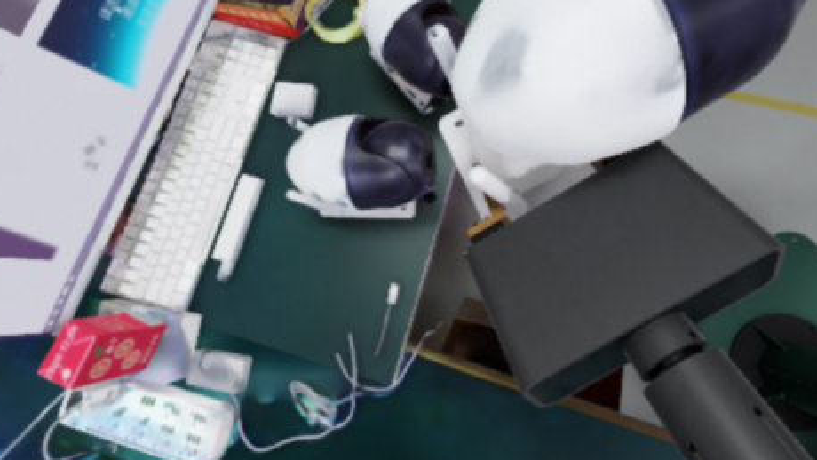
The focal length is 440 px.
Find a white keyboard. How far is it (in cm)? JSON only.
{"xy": [208, 174], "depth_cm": 67.8}
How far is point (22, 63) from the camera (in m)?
0.448
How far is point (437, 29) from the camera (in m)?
0.230
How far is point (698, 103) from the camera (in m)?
0.206
